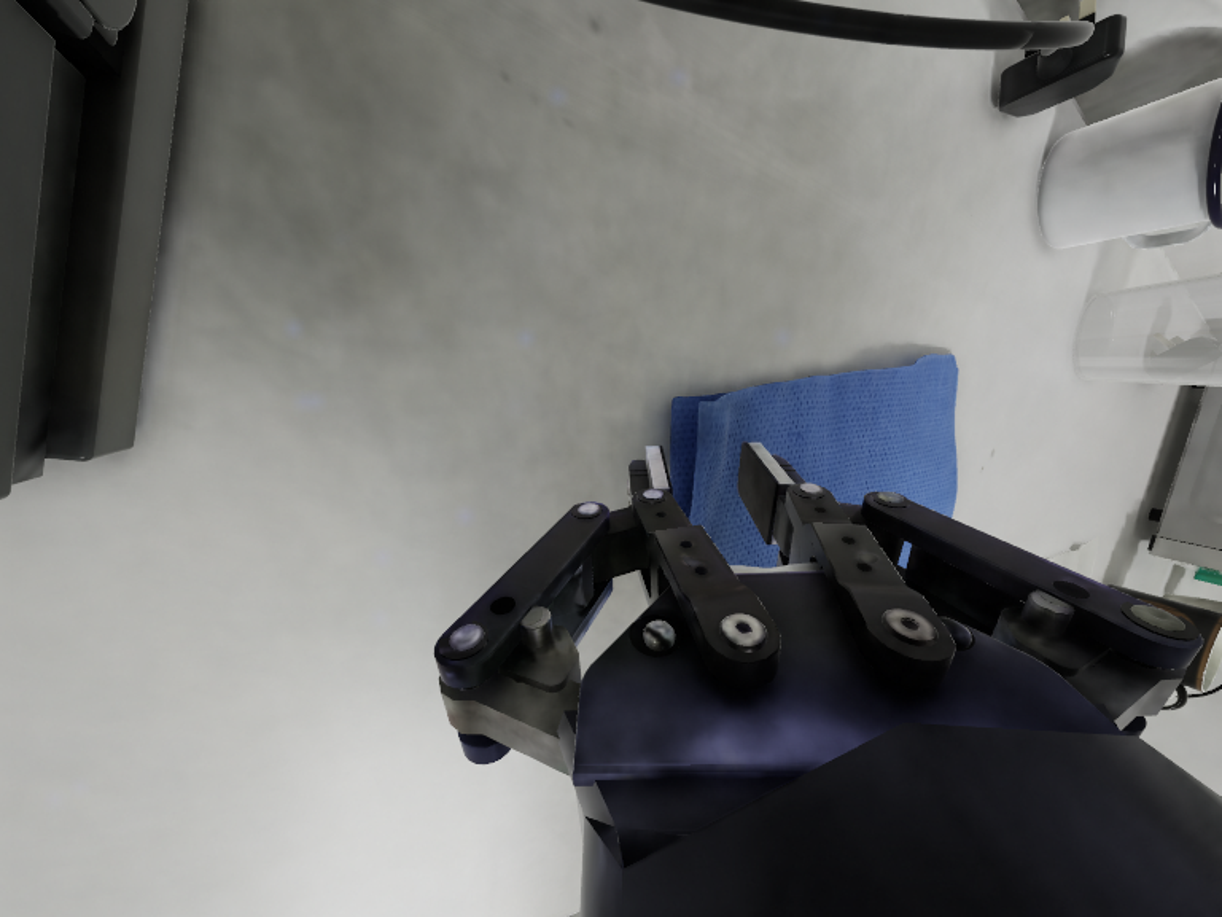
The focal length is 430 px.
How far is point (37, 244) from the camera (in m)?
0.085
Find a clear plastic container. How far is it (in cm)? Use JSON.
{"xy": [1168, 336], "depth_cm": 33.7}
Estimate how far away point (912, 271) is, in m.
0.267
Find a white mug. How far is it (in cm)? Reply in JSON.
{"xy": [1181, 137], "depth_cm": 25.6}
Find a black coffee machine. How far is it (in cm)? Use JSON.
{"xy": [105, 252], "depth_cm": 9.6}
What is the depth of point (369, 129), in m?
0.134
